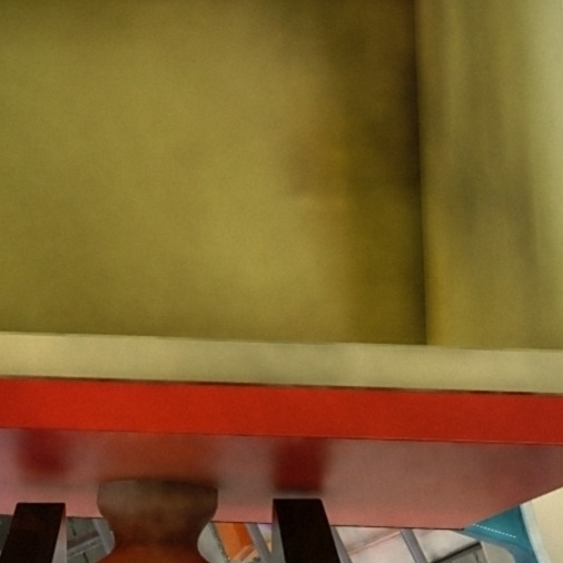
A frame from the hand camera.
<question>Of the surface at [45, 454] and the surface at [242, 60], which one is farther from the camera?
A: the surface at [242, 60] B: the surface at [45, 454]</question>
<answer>A</answer>
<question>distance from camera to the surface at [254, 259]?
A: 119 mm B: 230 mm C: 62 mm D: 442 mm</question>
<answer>B</answer>
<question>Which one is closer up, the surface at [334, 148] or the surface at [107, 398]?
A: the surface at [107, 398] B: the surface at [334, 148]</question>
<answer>A</answer>
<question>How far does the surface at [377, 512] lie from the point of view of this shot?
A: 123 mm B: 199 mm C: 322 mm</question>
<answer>B</answer>
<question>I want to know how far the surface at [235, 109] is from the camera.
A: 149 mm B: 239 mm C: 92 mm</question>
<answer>B</answer>
